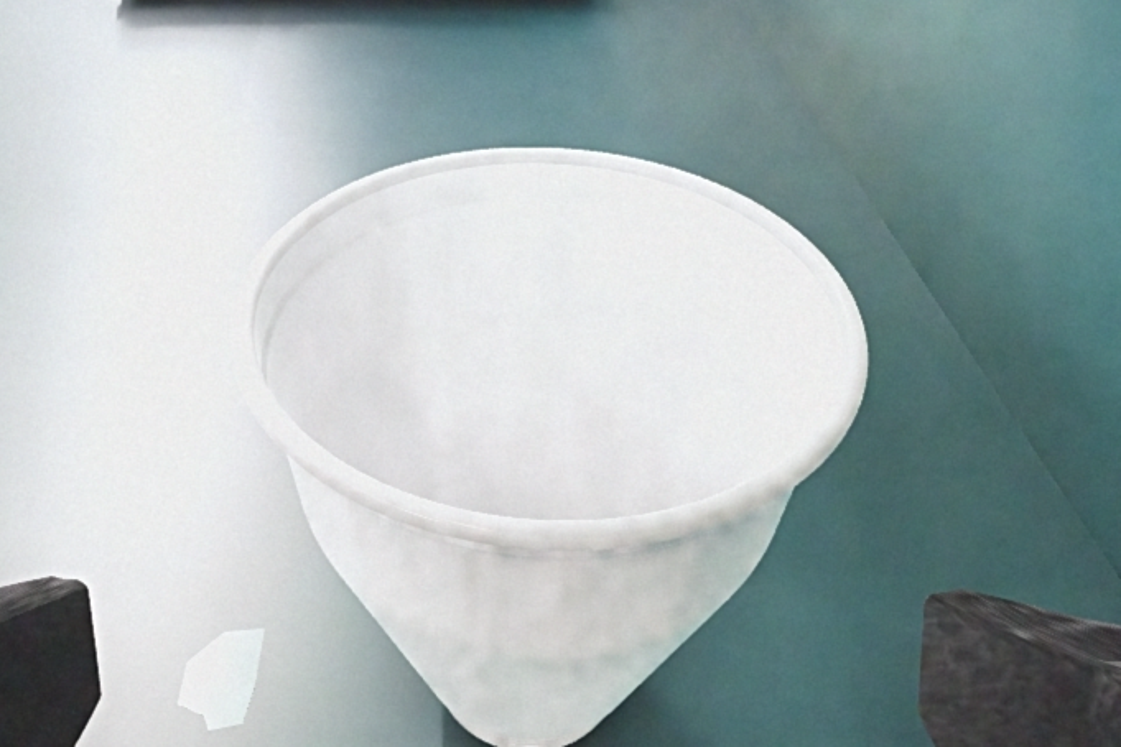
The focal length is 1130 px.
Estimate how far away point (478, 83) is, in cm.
37.6
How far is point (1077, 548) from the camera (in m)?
0.214
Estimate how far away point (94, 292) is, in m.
0.278
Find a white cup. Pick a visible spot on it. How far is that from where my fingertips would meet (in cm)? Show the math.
Where the fingertips would meet: at (496, 623), depth ~ 9.5 cm
White cup: at (496, 346), depth ~ 19.0 cm
Forward = object depth - fingertip depth = 19.0 - 9.5 = 9.5 cm
Right of the fingertips ~ 0.1 cm
Down from the fingertips ~ -1.7 cm
Straight-line distance = sqrt(forward**2 + right**2 + down**2) = sqrt(9.5**2 + 0.1**2 + (-1.7)**2) = 9.7 cm
